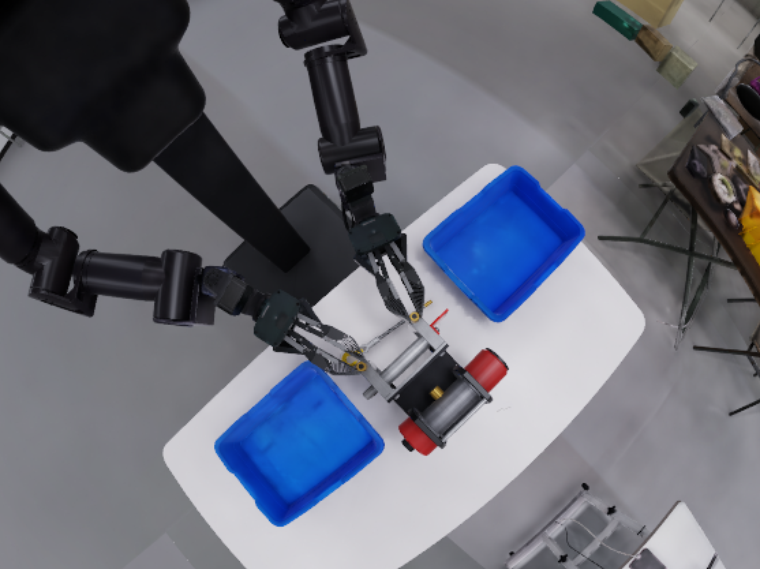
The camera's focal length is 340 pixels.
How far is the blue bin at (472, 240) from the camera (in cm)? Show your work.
Real size ≈ 24.0 cm
Edge pixels: (466, 202), (544, 280)
Apparent size = √((544 − 466)² + (280 − 202)²) = 110 px
Depth = focal length × real size ÷ apparent size = 340 × 24.0 ÷ 110 = 74.2 cm
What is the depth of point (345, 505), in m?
0.66
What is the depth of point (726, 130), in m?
0.86
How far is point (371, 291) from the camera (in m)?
0.76
